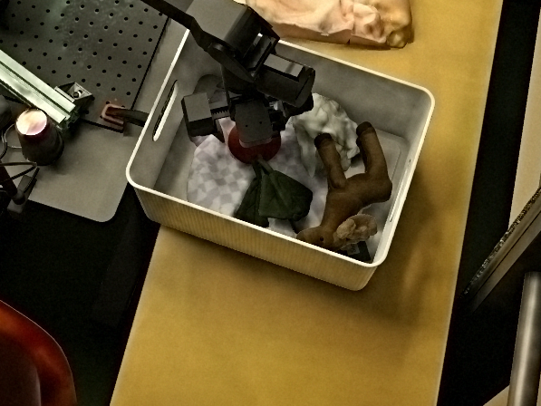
distance from camera to pixel (289, 132)?
Roughly 1.63 m.
depth from camera for pixel (338, 20)
Its depth is about 1.71 m.
Which is further into the scene, the brown plush moose at (347, 230) or pixel (12, 296)?
Looks like pixel (12, 296).
The brown plush moose at (347, 230) is how far from pixel (106, 96)?
My estimate is 0.45 m.
Determine whether pixel (106, 96) or pixel (35, 236) is closer to the camera.
Going with pixel (106, 96).
what is distance of pixel (110, 345) to the camera
Pixel (110, 345) sits about 2.31 m away.
What depth would a depth sensor at the camera report for pixel (513, 102)?
Maybe 2.51 m.
What's the 3D distance pixel (35, 236) to pixel (12, 296)?
Looks like 0.15 m.
